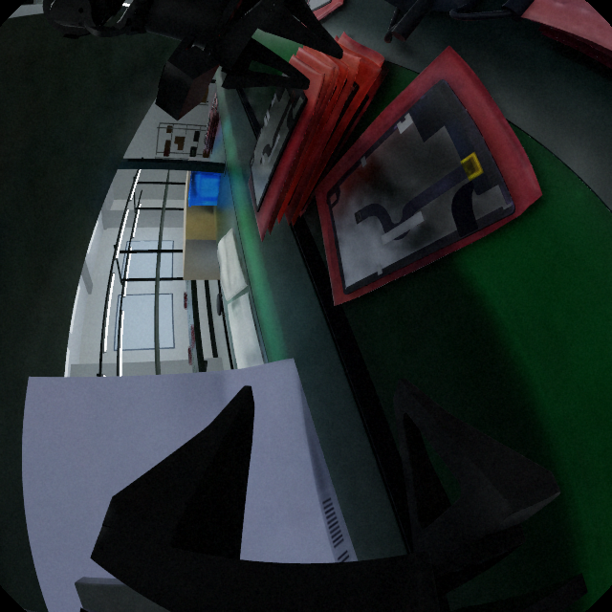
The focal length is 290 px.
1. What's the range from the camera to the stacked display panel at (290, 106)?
34.6 cm
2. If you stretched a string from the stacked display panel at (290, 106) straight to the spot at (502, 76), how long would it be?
29.5 cm
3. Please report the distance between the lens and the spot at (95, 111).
48.1 cm
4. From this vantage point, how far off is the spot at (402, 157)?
25.2 cm
